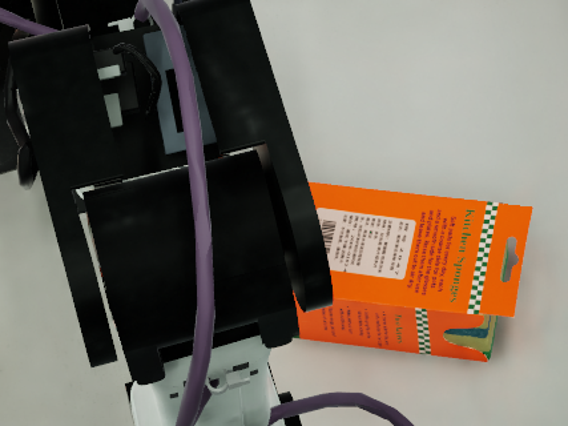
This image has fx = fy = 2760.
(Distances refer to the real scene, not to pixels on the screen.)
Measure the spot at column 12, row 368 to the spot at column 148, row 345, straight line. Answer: 47.0 centimetres.
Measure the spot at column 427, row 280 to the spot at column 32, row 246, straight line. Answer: 22.7 centimetres.
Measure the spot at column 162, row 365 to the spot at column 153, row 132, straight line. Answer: 8.8 centimetres.
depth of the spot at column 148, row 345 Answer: 98.2 centimetres.
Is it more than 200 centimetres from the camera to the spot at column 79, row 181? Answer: No.
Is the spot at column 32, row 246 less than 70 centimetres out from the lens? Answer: No.
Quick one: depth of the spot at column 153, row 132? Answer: 103.1 centimetres.
